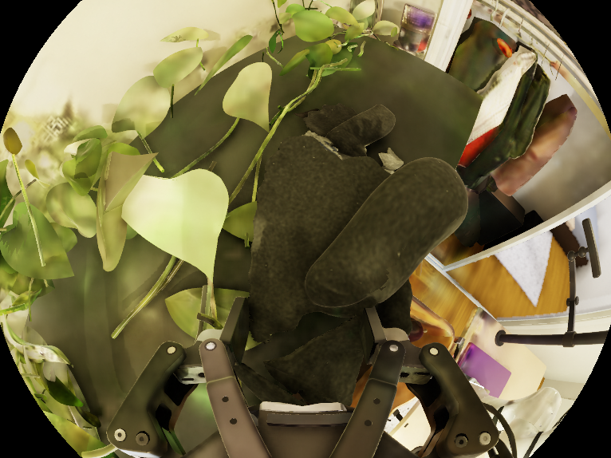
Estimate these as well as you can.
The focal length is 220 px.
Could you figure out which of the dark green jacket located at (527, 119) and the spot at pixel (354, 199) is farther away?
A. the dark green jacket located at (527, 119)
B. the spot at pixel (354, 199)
A
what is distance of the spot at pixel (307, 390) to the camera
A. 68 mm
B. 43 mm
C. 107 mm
C
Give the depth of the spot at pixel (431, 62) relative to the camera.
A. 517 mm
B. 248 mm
A
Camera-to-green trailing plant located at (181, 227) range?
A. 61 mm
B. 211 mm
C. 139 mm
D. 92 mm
C
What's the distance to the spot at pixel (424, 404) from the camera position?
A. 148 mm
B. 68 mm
B
